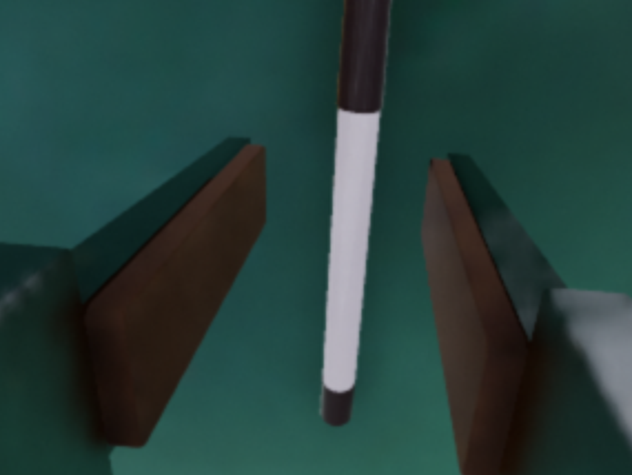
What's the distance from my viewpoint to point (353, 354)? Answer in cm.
11.1

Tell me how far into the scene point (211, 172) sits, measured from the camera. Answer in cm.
6.4

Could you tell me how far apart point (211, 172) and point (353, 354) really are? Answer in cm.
6.4

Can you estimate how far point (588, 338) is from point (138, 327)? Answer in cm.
3.4

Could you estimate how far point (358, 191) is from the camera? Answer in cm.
9.0

